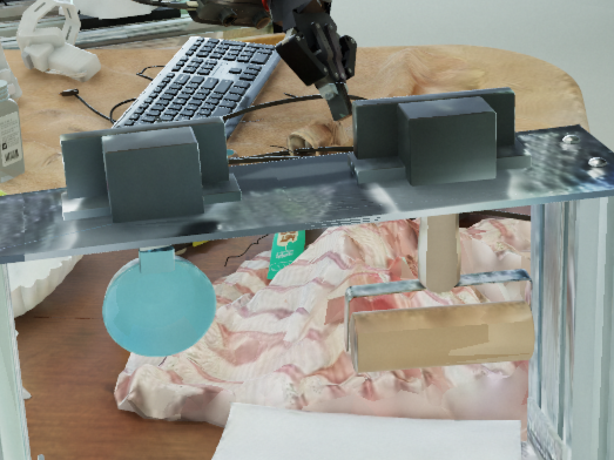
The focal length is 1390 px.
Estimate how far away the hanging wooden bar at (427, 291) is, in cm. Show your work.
Actual size ≈ 12.6 cm
Edges: (345, 298), (532, 283)
Size in pixels = √((532 - 345)² + (298 - 283)²) = 188 px
Distance = focal length × actual size / size in pixels = 1390 × 12.6 / 188 = 93.2 cm
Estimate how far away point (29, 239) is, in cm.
81.2
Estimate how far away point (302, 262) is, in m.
1.21
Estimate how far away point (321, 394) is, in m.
1.06
